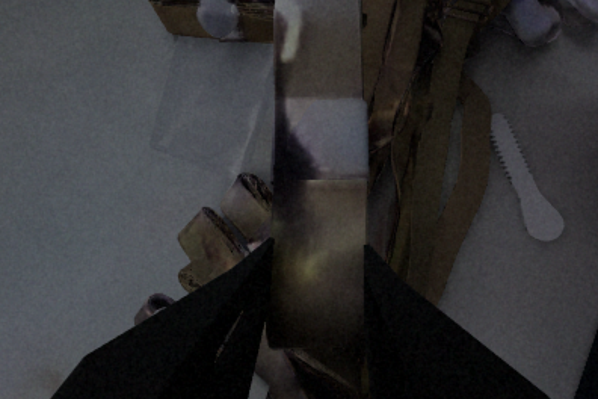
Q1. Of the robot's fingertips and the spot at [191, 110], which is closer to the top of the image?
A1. The spot at [191, 110] is closer to the top edge than the robot's fingertips.

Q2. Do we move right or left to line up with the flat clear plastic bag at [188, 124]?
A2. Left, no doubt.

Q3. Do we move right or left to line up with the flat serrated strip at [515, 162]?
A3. Right, no doubt.

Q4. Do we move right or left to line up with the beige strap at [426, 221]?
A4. Right, no doubt.

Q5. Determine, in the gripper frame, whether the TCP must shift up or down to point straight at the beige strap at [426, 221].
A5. Move the gripper down.

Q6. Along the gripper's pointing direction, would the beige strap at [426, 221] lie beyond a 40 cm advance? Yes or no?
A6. no

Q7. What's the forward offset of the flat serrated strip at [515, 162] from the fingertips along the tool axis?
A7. 231 mm in the pointing direction.

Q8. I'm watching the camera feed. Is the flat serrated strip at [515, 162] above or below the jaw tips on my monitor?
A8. The flat serrated strip at [515, 162] appears above the jaw tips in the camera image.

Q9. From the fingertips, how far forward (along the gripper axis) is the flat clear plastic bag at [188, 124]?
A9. Estimated 238 mm.

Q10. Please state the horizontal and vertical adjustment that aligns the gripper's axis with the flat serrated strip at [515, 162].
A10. Shift 251 mm to the right and 48 mm down.

